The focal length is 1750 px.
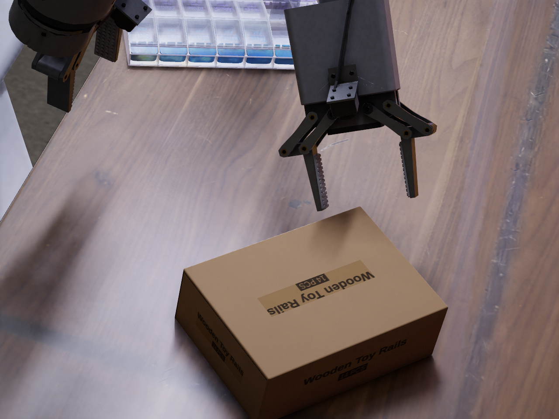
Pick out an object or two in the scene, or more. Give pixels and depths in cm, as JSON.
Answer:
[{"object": "brown cardboard box", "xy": [319, 326], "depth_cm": 158.7}]

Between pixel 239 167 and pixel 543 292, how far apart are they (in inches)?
13.25

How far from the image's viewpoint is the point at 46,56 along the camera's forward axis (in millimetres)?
1590

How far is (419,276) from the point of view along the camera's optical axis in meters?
1.65

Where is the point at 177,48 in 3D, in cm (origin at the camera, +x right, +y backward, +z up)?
(-11.1, -191.2, 17.5)

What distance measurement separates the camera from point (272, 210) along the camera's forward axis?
5.853ft

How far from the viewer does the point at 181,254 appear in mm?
1719

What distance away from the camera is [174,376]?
1607mm

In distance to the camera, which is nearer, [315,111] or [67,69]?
[67,69]

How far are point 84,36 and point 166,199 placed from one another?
0.54 meters

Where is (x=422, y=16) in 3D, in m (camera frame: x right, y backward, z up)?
(0.168, -2.058, 0.227)

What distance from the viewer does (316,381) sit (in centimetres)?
158.4

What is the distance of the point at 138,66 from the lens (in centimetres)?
190.9

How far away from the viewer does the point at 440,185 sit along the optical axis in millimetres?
1853

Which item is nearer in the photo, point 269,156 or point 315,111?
point 315,111

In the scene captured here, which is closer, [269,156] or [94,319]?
[94,319]

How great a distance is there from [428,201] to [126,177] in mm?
316

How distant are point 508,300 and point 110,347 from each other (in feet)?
1.33
